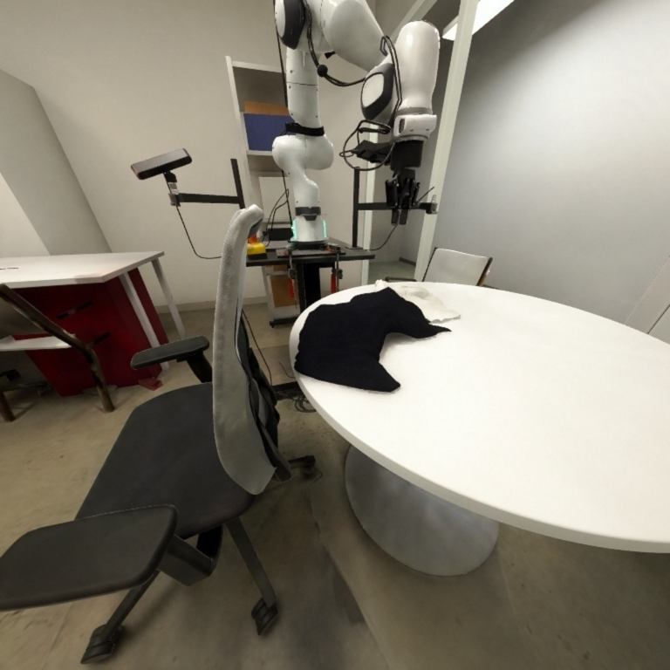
What depth does the camera see the black cloth @ 351,336 at? I need it in centimeters. Number only.
46.0
Which of point 346,540 and point 67,379 is at the greater distance from the camera?
point 67,379
So is point 105,529 further from the camera than 20 centimetres, would you say? Answer yes or no.
yes
between point 341,454 and point 273,188 which is further from camera
point 273,188
Need depth of point 441,613 from the camera. I need it in centimeters. Number only.
61.9
